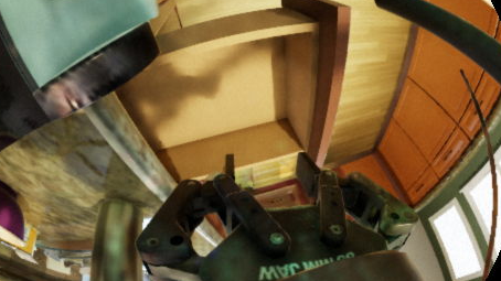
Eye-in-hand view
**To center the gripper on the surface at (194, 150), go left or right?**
The answer is left.

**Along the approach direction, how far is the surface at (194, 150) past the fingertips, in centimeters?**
The surface at (194, 150): 20.6 cm.

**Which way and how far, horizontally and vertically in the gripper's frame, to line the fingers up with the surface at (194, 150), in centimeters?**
The gripper should go 9.7 cm to the left and 7.3 cm down.

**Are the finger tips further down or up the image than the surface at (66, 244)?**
In the image, the finger tips appear further up.

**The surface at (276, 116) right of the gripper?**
Yes

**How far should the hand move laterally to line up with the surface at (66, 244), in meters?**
0.357 m to the left.

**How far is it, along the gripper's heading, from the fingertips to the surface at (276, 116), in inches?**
9.2 in in the pointing direction.

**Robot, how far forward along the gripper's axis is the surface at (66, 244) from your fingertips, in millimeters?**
Around 36 mm forward.

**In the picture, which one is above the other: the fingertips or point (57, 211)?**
The fingertips appear above point (57, 211) in the picture.

